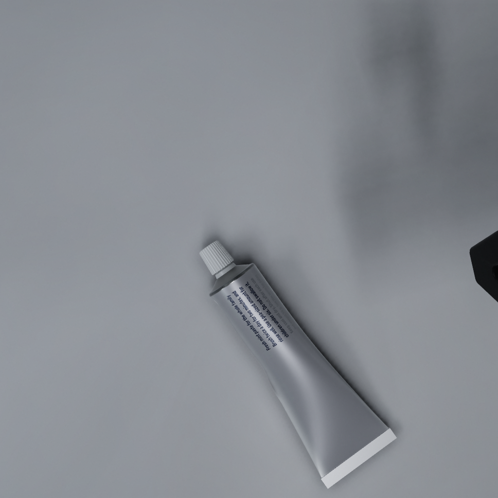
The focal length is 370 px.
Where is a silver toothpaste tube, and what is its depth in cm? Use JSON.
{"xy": [334, 421], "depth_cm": 22.3}
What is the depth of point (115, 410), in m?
0.241
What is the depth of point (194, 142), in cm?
25.4
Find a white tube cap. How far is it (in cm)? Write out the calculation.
Location: (218, 253)
Opposite edges: (207, 245), (223, 267)
Size in the image = sqrt((223 - 207)**2 + (267 - 245)**2) = 27 px
True size ~ 1.6 cm
Distance from the camera = focal length * true size / size in the image = 370 * 1.6 / 27 = 21.9 cm
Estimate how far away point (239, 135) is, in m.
0.254
